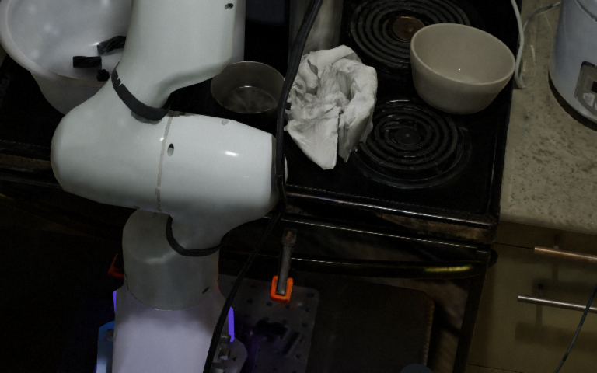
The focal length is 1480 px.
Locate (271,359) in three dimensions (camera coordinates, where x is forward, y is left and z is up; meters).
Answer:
(1.883, 0.034, -0.220)

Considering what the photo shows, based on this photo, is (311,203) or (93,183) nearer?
(93,183)

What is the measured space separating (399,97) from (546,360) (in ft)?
1.747

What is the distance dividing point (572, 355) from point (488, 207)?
451mm

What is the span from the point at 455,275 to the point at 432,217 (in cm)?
10.3

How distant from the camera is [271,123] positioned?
2.153 metres

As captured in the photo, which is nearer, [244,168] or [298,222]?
[244,168]

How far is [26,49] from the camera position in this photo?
83.36 inches

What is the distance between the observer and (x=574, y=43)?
2151 mm

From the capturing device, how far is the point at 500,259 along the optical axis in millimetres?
2246

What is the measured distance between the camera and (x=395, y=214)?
2.034m

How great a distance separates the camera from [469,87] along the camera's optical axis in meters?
2.091

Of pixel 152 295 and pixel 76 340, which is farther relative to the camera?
pixel 76 340

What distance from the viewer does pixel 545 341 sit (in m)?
2.368

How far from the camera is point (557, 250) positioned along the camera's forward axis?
7.083 feet

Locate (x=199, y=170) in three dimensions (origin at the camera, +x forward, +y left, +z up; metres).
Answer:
(1.548, 0.104, 0.017)

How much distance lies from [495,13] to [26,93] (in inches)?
29.36
